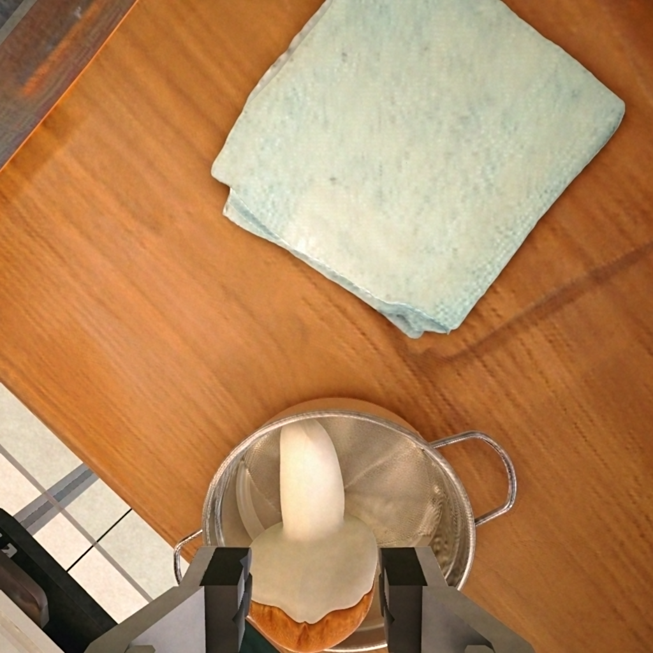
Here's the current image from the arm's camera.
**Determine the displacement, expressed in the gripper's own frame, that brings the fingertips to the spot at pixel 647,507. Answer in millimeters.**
Right by 140 mm, down by 10 mm, forward by 48 mm

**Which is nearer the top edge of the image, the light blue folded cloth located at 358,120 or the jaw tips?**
The light blue folded cloth located at 358,120

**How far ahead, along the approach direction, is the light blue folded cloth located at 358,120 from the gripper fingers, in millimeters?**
~33 mm

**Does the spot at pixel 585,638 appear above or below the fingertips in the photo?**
Below

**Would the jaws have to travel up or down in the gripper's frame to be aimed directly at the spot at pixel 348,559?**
Down

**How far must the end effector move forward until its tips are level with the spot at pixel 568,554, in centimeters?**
~5.3 cm

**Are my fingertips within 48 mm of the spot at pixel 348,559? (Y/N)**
Y

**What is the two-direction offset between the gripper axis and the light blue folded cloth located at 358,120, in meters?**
Right by 0.015 m, up by 0.142 m

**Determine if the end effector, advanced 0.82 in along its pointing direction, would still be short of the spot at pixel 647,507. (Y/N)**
Y

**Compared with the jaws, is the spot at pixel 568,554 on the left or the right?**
Right

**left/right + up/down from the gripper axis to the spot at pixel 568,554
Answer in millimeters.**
Right by 110 mm, down by 34 mm

